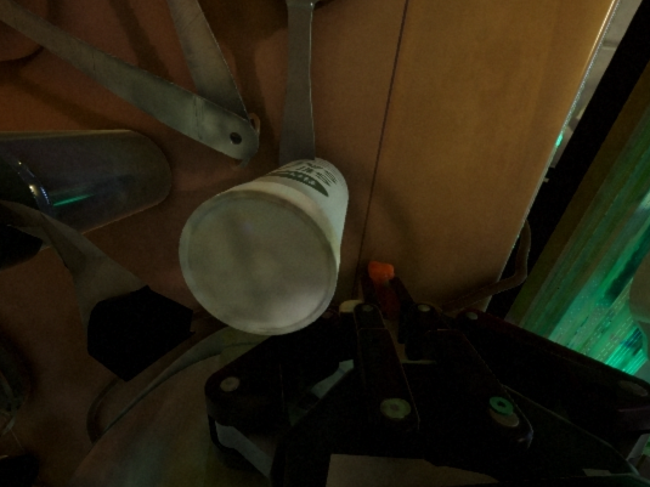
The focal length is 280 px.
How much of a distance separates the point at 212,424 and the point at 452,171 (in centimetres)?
14.9

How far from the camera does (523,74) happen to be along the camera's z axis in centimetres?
13.0

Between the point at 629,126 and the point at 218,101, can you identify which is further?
the point at 629,126

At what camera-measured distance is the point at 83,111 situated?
0.153 meters

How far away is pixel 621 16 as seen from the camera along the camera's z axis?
802mm

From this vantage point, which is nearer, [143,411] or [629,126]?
[143,411]

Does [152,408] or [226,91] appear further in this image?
[152,408]

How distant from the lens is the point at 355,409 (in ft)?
0.234

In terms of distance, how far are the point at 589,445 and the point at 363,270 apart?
12.0 cm

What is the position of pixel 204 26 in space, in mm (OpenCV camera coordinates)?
(-43, -78, 108)

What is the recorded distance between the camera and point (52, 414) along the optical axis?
256mm

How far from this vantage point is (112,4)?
0.444 feet

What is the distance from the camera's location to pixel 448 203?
0.153 metres

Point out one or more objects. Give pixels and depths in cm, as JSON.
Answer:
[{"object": "white canister", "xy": [293, 256], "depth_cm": 7.1}]

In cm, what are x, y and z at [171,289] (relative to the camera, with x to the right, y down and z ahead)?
(-10.4, 3.2, 19.1)

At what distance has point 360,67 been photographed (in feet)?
0.442

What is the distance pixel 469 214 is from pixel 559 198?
0.253 metres

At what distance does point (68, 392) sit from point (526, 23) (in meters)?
0.399
